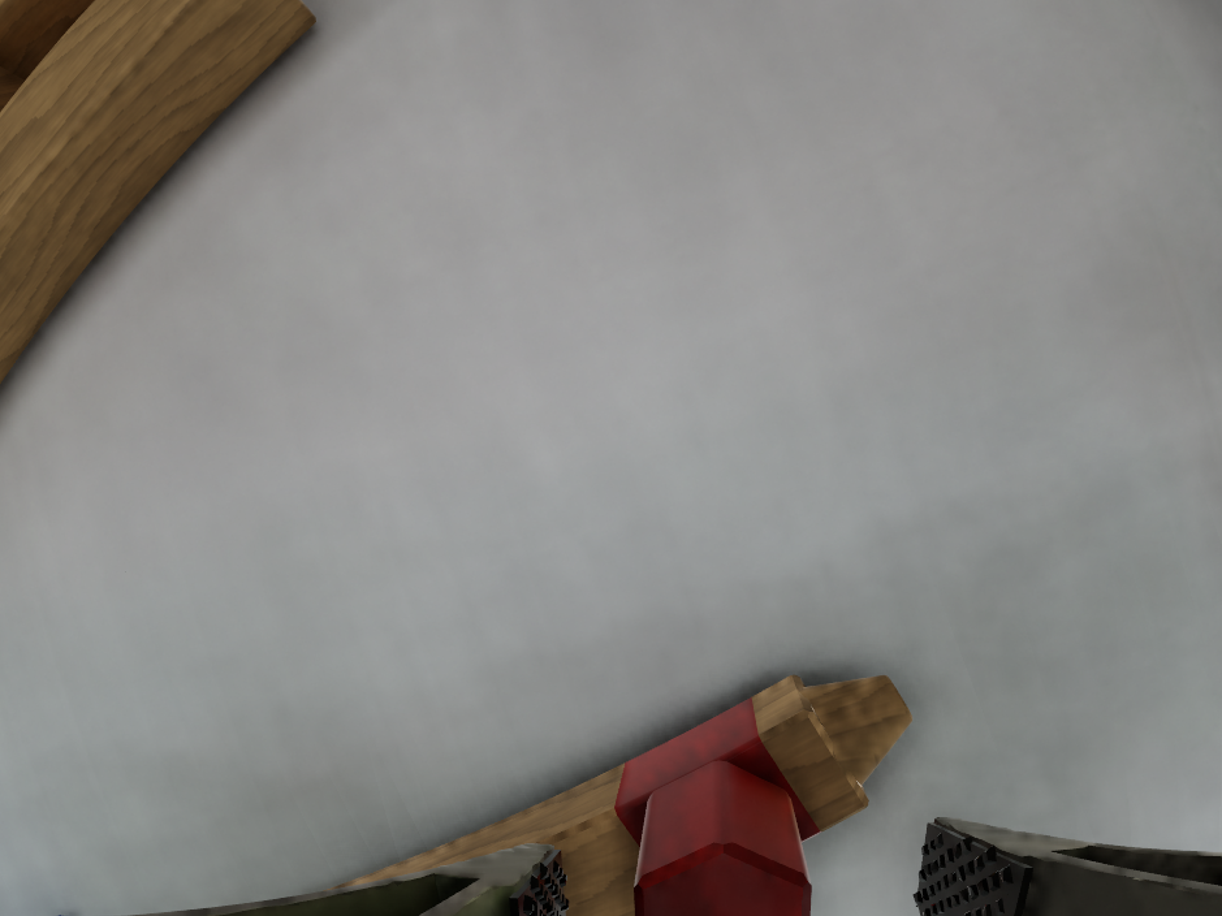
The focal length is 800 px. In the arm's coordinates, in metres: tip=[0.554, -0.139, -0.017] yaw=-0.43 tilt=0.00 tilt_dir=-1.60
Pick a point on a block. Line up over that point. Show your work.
Block: at (5, 225)
Where the gripper would land: (738, 832)
Offset right in the picture: about -0.114 m
Offset up in the picture: about 0.078 m
Picture right, in the arm's axes = (cos(yaw), sin(yaw)) = (cos(-0.43), sin(-0.43)) = (0.909, -0.417)
Picture up, in the arm's axes = (-sin(yaw), cos(yaw)) = (0.417, 0.909)
Move = offset right * picture right + offset up * picture up = -0.114 * (0.909, -0.417) + 0.078 * (0.417, 0.909) = (-0.071, 0.118) m
New position = tip + move = (0.554, -0.139) + (-0.071, 0.118) = (0.483, -0.021) m
Distance to move = sqrt((-0.071)^2 + 0.118^2) = 0.138 m
Lined up already (within 0.02 m)? 0.138 >= 0.02, so no
